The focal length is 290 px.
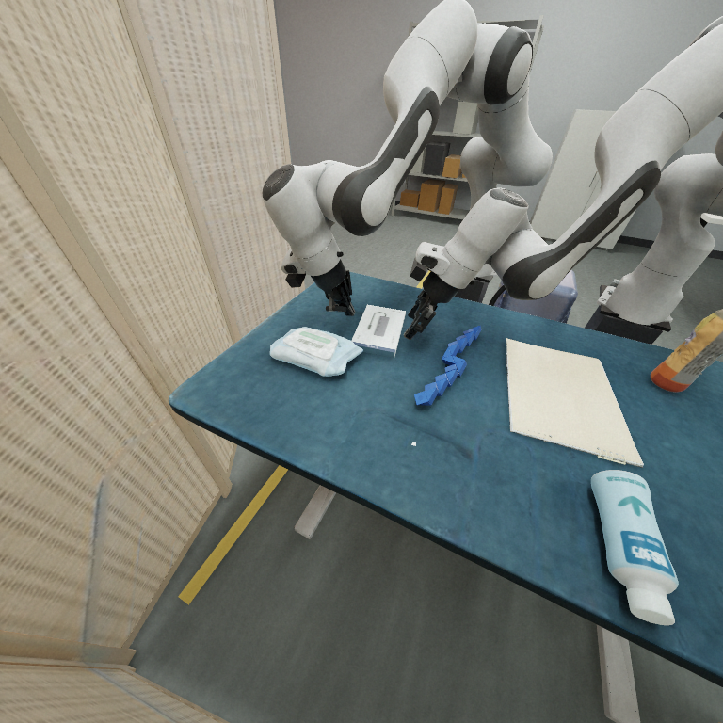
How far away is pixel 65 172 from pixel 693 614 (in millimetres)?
1121

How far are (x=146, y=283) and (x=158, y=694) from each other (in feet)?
3.253

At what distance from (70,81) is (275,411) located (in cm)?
68.9

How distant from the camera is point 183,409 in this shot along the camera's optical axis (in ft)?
1.841

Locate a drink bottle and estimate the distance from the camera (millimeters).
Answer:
(670, 377), 621 millimeters

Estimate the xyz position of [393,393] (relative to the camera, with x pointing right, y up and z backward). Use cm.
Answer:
(6.8, -6.8, -60.9)

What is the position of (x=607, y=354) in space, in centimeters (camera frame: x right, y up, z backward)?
(61.9, 1.8, -73.1)

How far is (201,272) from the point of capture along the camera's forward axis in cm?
100.5

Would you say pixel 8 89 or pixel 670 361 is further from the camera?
pixel 670 361

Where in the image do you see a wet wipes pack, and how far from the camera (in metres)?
(319, 355), 0.621 metres

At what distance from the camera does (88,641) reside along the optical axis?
0.685 metres

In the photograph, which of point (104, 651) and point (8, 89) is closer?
point (8, 89)

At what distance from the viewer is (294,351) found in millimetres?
636

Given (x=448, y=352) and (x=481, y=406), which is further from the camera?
(x=448, y=352)

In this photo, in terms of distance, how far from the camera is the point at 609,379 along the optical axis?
662mm

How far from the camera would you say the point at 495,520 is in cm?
43.0

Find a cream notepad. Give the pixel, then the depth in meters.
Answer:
(560, 402), 0.598 meters

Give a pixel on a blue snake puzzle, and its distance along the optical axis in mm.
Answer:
(428,392), 569 mm

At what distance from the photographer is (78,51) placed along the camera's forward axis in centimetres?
53.3

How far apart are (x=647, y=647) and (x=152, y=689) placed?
40.96 inches

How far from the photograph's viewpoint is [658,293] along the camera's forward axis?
30.97 inches
